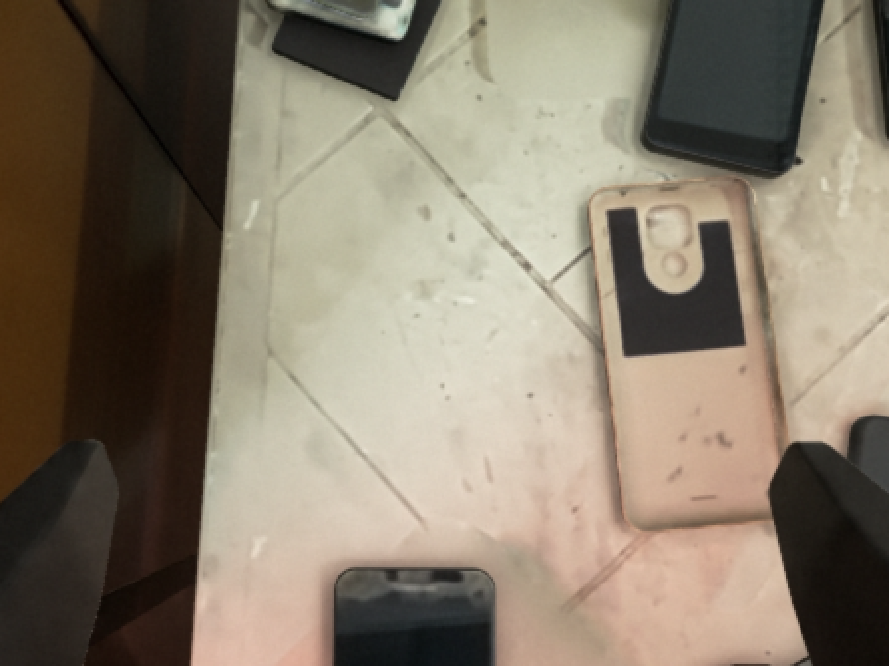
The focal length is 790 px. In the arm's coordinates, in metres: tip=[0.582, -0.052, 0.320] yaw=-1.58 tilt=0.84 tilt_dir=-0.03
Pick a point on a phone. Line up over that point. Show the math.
Phone: pixel (432, 627)
Going straight down, the gripper lands at: (402, 465)
Error right in the image ≈ 0.013 m
Error up in the image ≈ -0.072 m
Image right, in the arm's axes = (cos(yaw), sin(yaw)) = (cos(-1.58), sin(-1.58)) = (-0.009, -1.000)
Image up, in the arm's axes = (-sin(yaw), cos(yaw)) = (1.000, -0.009)
Move = error right * image right + error up * image up = 0.013 * (-0.009, -1.000) + (-0.072) * (1.000, -0.009) = (-0.072, -0.012) m
Target = tip + move = (0.582, -0.052) + (-0.072, -0.012) = (0.510, -0.064) m
Distance to move = sqrt((-0.072)^2 + (-0.012)^2) = 0.073 m
Lined up already (within 0.02 m)? 0.073 >= 0.02, so no
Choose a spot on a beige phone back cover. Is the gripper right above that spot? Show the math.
Beige phone back cover: pixel (665, 392)
Going straight down, the gripper lands at: (402, 465)
Error right in the image ≈ 0.123 m
Error up in the image ≈ 0.033 m
Image right, in the arm's axes = (cos(yaw), sin(yaw)) = (cos(-1.58), sin(-1.58)) = (-0.009, -1.000)
Image up, in the arm's axes = (-sin(yaw), cos(yaw)) = (1.000, -0.009)
Move = error right * image right + error up * image up = 0.123 * (-0.009, -1.000) + 0.033 * (1.000, -0.009) = (0.032, -0.123) m
Target = tip + move = (0.582, -0.052) + (0.032, -0.123) = (0.614, -0.175) m
Distance to move = sqrt(0.032^2 + (-0.123)^2) = 0.127 m
Lined up (within 0.02 m)? 0.127 >= 0.02, so no
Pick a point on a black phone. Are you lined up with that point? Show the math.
Black phone: pixel (750, 82)
Going straight down, the gripper lands at: (402, 465)
Error right in the image ≈ 0.163 m
Error up in the image ≈ 0.179 m
Image right, in the arm's axes = (cos(yaw), sin(yaw)) = (cos(-1.58), sin(-1.58)) = (-0.009, -1.000)
Image up, in the arm's axes = (-sin(yaw), cos(yaw)) = (1.000, -0.009)
Move = error right * image right + error up * image up = 0.163 * (-0.009, -1.000) + 0.179 * (1.000, -0.009) = (0.178, -0.165) m
Target = tip + move = (0.582, -0.052) + (0.178, -0.165) = (0.760, -0.217) m
Distance to move = sqrt(0.178^2 + (-0.165)^2) = 0.243 m
Lined up (within 0.02 m)? 0.243 >= 0.02, so no
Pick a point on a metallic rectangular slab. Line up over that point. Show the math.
Metallic rectangular slab: pixel (388, 28)
Going straight down, the gripper lands at: (402, 465)
Error right in the image ≈ -0.006 m
Error up in the image ≈ 0.203 m
Image right, in the arm's axes = (cos(yaw), sin(yaw)) = (cos(-1.58), sin(-1.58)) = (-0.009, -1.000)
Image up, in the arm's axes = (-sin(yaw), cos(yaw)) = (1.000, -0.009)
Move = error right * image right + error up * image up = -0.006 * (-0.009, -1.000) + 0.203 * (1.000, -0.009) = (0.203, 0.004) m
Target = tip + move = (0.582, -0.052) + (0.203, 0.004) = (0.785, -0.048) m
Distance to move = sqrt(0.203^2 + 0.004^2) = 0.203 m
Lined up already (within 0.02 m)? 0.203 >= 0.02, so no
